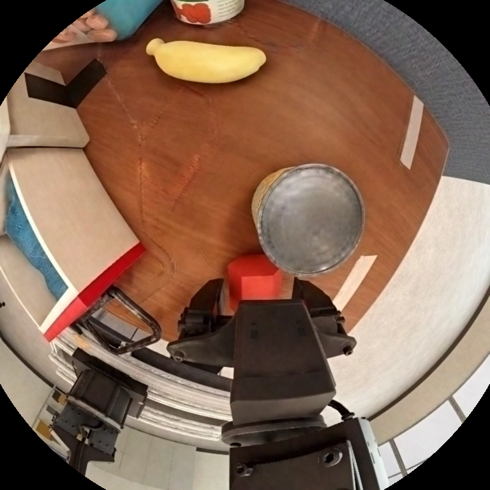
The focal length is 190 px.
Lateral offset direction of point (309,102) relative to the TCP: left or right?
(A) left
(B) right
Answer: B
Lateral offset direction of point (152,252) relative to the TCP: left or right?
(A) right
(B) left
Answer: B
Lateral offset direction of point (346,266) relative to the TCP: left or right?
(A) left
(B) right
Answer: B
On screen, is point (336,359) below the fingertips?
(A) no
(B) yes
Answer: B
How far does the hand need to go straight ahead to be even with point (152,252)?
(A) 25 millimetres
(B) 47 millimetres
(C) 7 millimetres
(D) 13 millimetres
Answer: A
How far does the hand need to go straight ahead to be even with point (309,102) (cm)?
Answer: 3.0 centimetres
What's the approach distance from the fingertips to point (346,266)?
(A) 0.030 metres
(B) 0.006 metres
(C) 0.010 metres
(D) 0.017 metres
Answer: A
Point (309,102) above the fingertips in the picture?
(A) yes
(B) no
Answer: A
